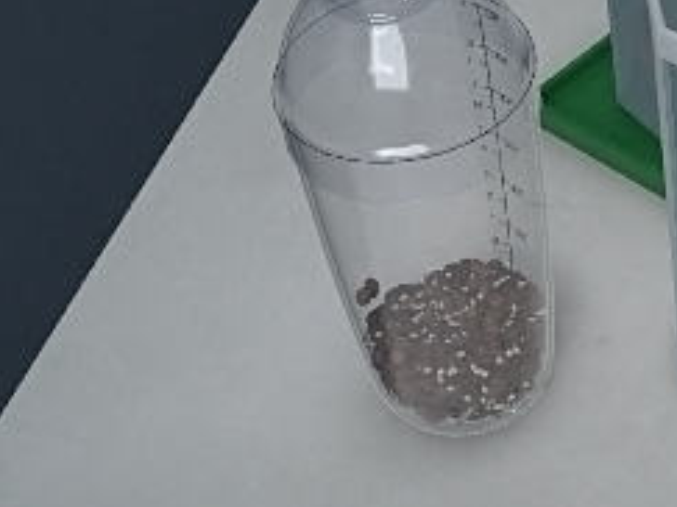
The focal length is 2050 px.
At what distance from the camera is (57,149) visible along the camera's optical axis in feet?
4.997

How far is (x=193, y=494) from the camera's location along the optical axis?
0.806m

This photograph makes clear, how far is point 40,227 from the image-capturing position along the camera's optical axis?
1.526m

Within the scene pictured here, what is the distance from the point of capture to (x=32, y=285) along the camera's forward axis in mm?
1533

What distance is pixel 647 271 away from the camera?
0.846 m

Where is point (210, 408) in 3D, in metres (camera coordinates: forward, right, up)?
(0.837, -0.052, -0.063)

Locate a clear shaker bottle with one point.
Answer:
(475, 330)

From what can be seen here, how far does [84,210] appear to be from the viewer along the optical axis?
1571 millimetres

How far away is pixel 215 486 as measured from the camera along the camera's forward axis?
2.646 feet

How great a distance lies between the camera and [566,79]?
92.7cm
